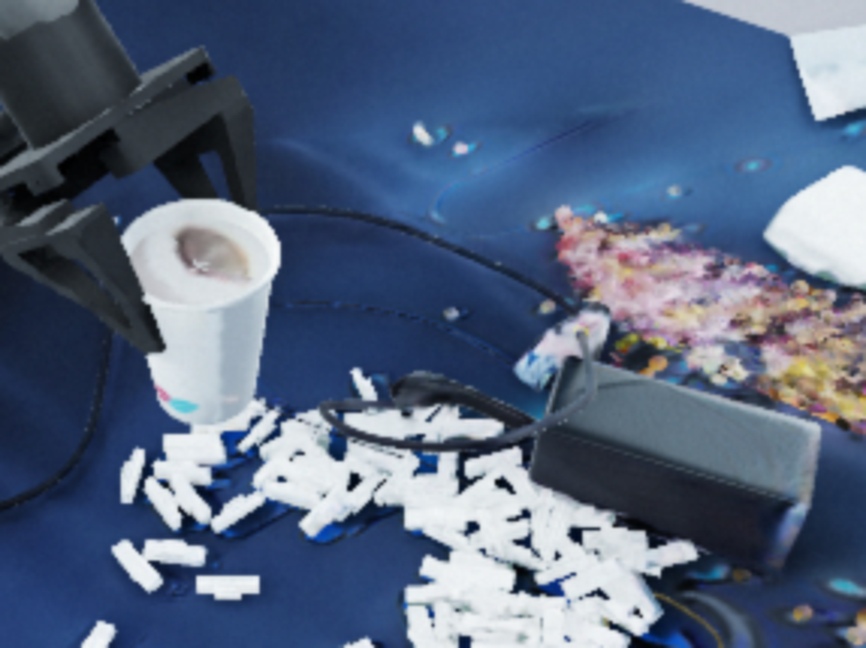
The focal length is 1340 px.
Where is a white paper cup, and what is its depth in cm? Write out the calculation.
Pixel: (227, 263)
Edge pixels: (191, 199), (238, 412)
Size in pixels = sqrt((238 - 191)^2 + (412 - 199)^2) = 218 px
Physical size: about 10.2 cm
Distance from the camera = focal length * physical size / size in pixels = 1340 * 10.2 / 218 = 62.7 cm
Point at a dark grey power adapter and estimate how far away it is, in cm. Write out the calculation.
Pixel: (677, 489)
Edge pixels: (655, 536), (697, 389)
Size in pixels = sqrt((697 - 655)^2 + (536 - 389)^2) = 153 px
Physical size: about 7.4 cm
Distance from the camera = focal length * physical size / size in pixels = 1340 * 7.4 / 153 = 64.8 cm
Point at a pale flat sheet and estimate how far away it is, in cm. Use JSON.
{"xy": [849, 82], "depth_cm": 89.3}
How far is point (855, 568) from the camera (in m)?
0.64
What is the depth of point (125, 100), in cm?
55.5
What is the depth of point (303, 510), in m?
0.67
